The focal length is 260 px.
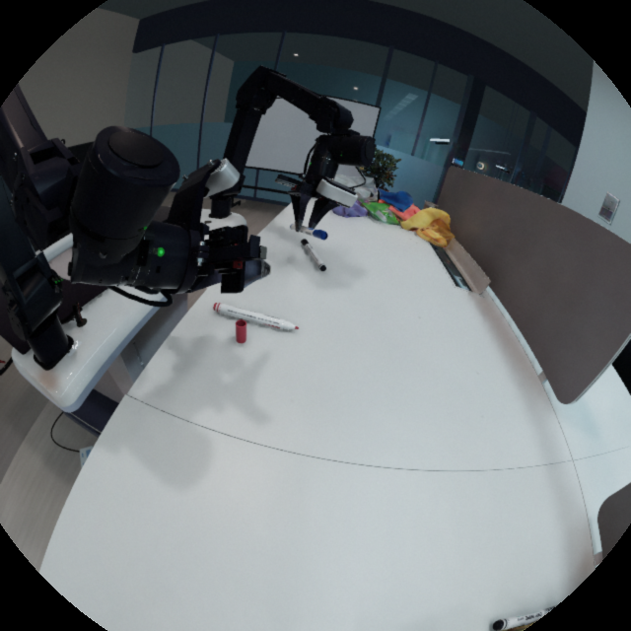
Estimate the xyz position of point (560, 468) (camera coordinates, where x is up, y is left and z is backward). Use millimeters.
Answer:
(-248, -396, -232)

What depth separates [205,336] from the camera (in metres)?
0.340

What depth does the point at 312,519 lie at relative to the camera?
0.188 m

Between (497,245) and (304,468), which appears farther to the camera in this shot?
(497,245)

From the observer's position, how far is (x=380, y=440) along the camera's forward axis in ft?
0.877

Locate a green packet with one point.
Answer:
(381,213)

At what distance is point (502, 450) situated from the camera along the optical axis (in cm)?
26.5

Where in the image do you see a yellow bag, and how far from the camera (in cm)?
(439, 230), 93.6 cm

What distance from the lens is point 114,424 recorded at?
20.7 cm

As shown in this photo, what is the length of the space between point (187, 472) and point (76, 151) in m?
0.817

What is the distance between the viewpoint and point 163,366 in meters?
0.285

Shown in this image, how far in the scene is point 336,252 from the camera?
640mm

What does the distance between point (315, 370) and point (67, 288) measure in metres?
0.486

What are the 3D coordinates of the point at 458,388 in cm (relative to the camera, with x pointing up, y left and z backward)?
(-11.3, -22.1, -34.9)

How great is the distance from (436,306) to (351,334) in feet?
0.825

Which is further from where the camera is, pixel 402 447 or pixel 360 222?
pixel 360 222

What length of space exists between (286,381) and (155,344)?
47.3cm

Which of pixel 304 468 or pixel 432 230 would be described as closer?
pixel 304 468

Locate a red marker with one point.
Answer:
[251,317]

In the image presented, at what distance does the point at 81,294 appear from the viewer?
333mm
